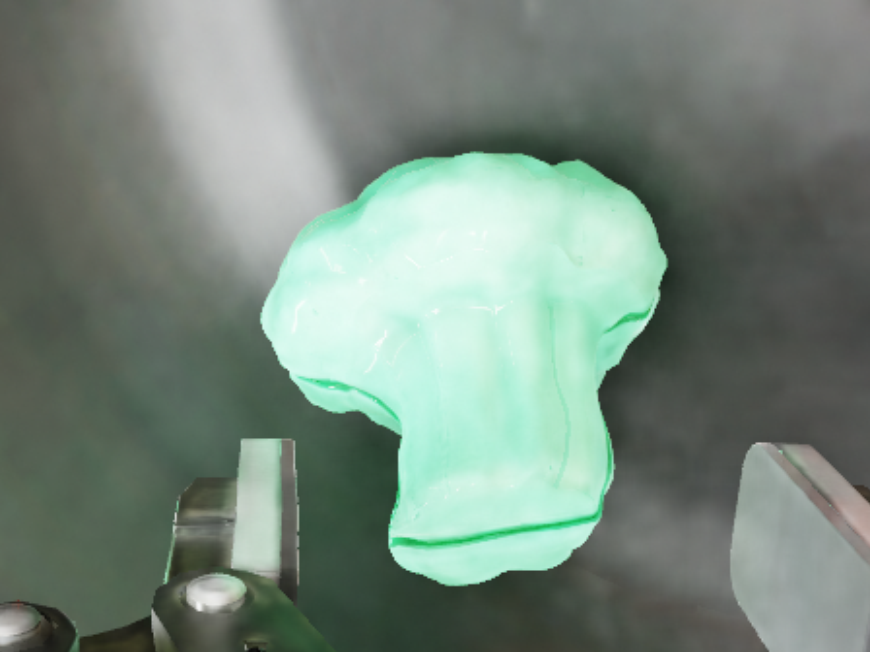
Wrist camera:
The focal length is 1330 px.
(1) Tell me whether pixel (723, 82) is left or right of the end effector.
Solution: From what I can see, right.
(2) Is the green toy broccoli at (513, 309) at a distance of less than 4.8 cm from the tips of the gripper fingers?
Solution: Yes
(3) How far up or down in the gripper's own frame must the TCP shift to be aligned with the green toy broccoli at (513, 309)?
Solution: It's 0.8 in up.
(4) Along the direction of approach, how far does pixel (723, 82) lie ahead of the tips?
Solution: Close to 1.2 in.
